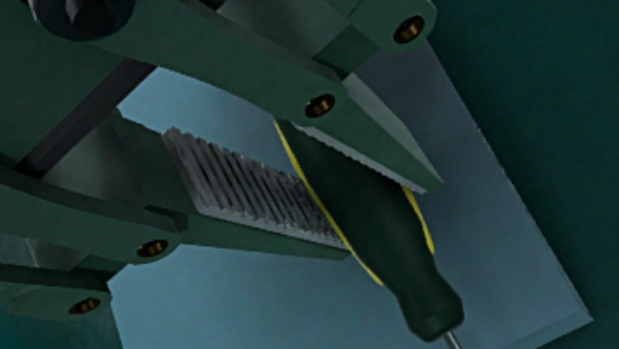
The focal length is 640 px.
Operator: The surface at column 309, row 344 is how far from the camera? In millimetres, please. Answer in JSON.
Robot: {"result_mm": 221}
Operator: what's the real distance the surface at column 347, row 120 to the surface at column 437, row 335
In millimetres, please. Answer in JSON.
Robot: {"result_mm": 66}
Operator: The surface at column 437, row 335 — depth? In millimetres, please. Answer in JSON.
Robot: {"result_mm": 161}
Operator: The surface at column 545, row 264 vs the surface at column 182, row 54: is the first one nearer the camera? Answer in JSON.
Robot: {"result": false}
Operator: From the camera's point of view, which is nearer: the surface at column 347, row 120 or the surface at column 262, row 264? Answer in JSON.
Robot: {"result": "surface at column 347, row 120"}
